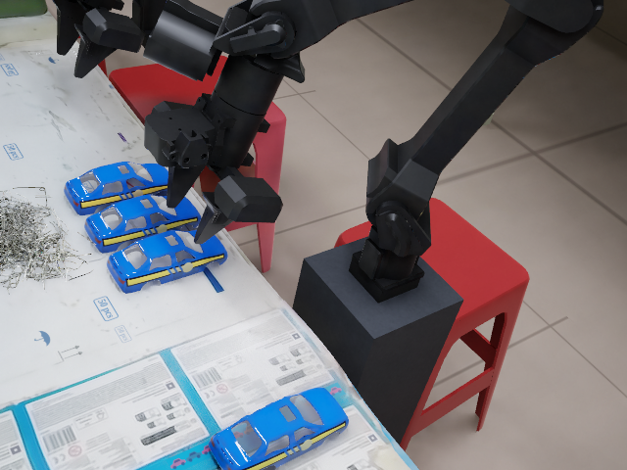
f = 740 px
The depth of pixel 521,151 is 101.1 inches.
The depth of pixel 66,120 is 39.4 inches.
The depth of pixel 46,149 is 37.4 inches.
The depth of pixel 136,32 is 33.6 inches.
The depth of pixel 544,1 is 23.9 inches.
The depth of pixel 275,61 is 27.5 inches.
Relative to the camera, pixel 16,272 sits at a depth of 30.7 inches.
